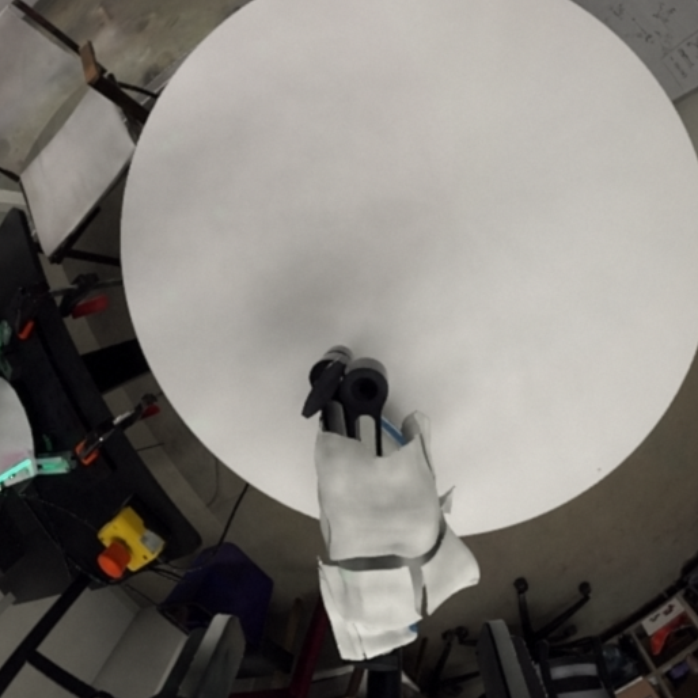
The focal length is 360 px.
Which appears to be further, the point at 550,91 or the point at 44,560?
the point at 44,560

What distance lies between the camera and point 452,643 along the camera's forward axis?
136.4 centimetres

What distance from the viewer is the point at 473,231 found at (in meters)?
0.394

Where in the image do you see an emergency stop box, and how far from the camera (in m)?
(131, 534), 0.372 m

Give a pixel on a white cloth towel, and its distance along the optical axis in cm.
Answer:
[365,577], 18.0 cm

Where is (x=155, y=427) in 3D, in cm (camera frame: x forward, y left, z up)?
(129.5, 77.8, -30.2)

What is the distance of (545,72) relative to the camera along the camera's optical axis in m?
0.340

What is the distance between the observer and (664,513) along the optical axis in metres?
1.140

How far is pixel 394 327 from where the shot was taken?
42.4 cm

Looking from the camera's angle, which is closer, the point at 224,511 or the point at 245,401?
the point at 245,401

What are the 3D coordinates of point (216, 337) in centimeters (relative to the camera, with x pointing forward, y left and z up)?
(44.9, 17.1, 1.6)

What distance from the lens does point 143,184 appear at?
1.386ft

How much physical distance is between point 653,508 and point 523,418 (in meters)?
1.517

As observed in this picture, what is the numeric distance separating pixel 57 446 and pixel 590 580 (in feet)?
6.717

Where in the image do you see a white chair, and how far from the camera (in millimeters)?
[53, 179], 744 millimeters

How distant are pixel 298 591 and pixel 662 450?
1.726 meters

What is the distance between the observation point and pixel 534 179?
0.373 m

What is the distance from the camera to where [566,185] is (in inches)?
14.50

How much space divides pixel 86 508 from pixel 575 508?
1582 mm

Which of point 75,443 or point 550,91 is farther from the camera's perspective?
point 75,443
